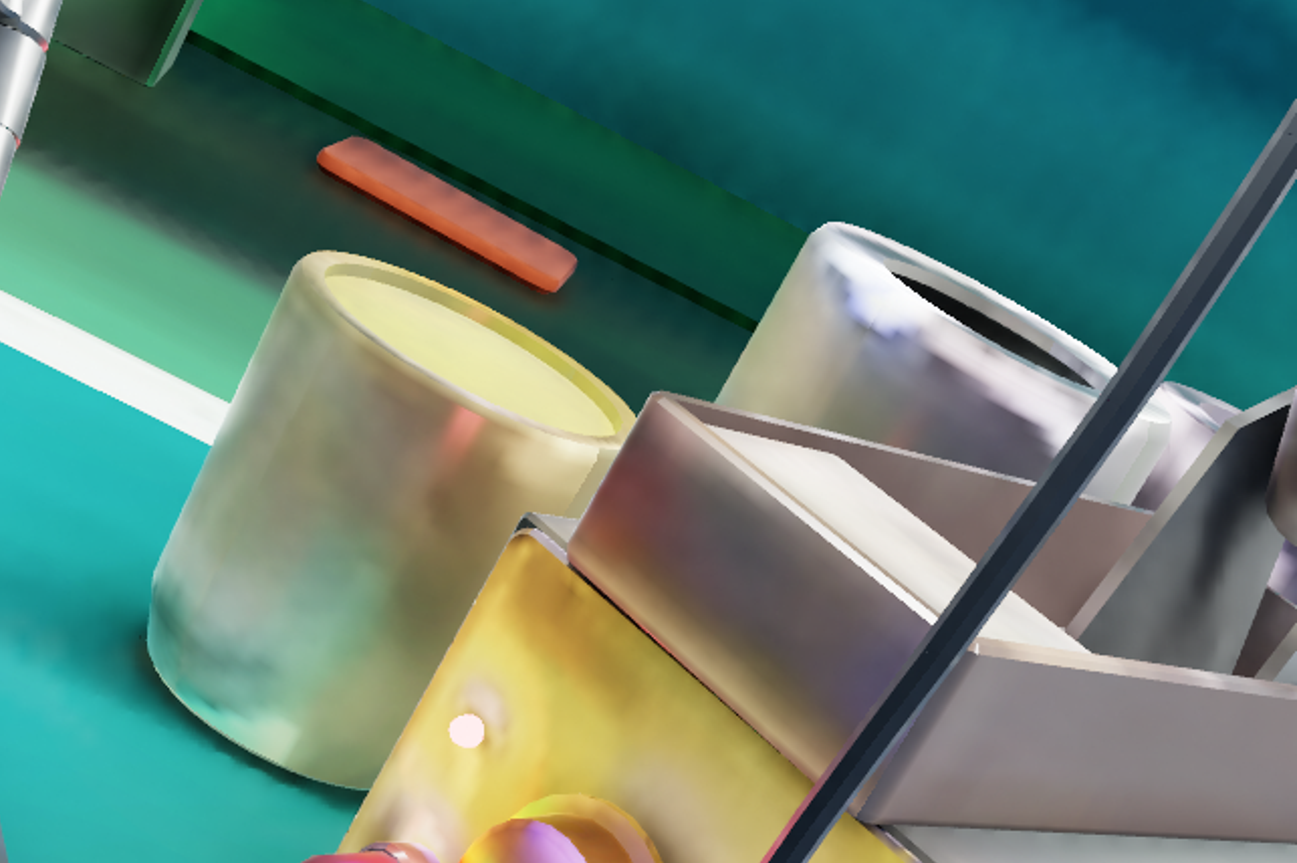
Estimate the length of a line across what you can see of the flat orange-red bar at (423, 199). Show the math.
Actual size ≈ 11.5 cm
Edge pixels: (328, 147), (566, 279)
Size in pixels = √((566 - 328)² + (279 - 147)²) = 272 px
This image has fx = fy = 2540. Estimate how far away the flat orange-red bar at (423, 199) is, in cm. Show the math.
Distance = focal length × actual size / size in pixels = 2540 × 11.5 / 272 = 107.4 cm
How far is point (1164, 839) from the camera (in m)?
0.425
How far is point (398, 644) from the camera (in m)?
0.499
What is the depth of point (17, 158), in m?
0.853
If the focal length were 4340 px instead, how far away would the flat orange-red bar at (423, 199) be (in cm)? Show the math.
Distance = focal length × actual size / size in pixels = 4340 × 11.5 / 272 = 183.5 cm
